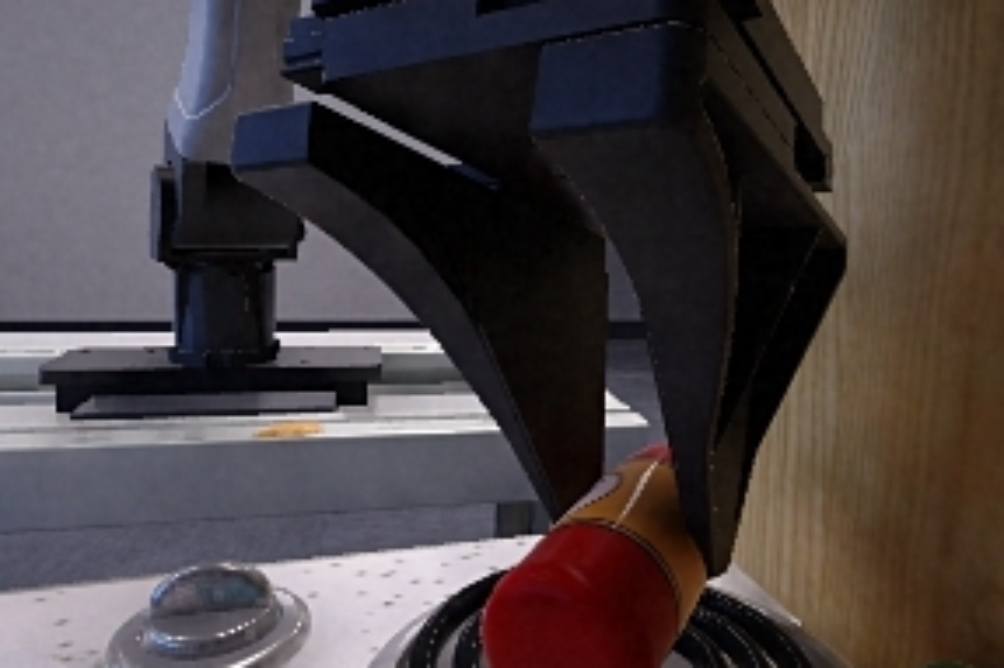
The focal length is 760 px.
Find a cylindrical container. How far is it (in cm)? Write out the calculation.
Pixel: (543, 645)
Edge pixels: (546, 532), (668, 653)
Span in the image = sqrt((668 - 546)**2 + (653 - 532)**2) = 172 px
Actual span ~ 3.1 cm
Depth = focal length * actual span / span in the image = 760 * 3.1 / 172 = 13.7 cm
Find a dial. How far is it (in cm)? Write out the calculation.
Pixel: (246, 599)
Edge pixels: (211, 559), (211, 656)
Span in the image = 656 - 559 = 97 px
Actual span ~ 2.6 cm
Depth = focal length * actual span / span in the image = 760 * 2.6 / 97 = 20.4 cm
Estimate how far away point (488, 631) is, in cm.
13.8
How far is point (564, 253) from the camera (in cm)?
18.1
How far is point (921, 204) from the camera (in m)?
0.197
